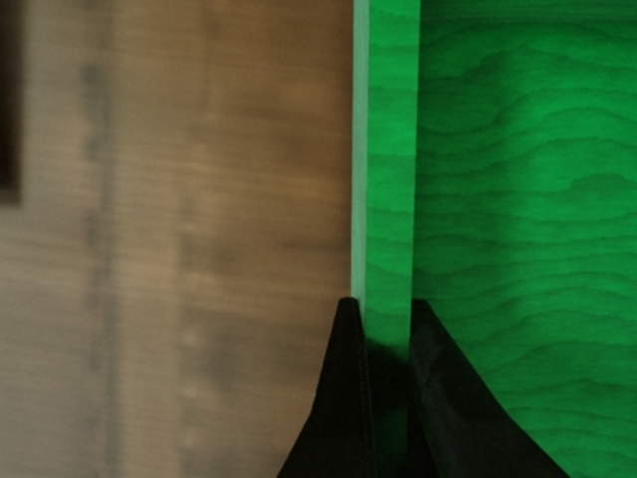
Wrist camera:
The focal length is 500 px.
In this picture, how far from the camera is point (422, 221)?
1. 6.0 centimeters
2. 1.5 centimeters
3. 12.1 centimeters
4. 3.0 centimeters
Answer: 3. 12.1 centimeters
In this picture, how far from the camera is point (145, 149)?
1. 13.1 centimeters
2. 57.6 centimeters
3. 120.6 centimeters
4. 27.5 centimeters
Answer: 1. 13.1 centimeters
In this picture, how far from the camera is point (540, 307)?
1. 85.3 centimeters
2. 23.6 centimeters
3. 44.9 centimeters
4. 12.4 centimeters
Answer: 4. 12.4 centimeters
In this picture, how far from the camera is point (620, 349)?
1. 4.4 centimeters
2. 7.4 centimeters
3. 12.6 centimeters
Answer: 3. 12.6 centimeters
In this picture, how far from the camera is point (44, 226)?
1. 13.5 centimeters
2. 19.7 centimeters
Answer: 1. 13.5 centimeters
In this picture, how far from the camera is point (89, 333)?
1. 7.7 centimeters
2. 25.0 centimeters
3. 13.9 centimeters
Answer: 3. 13.9 centimeters
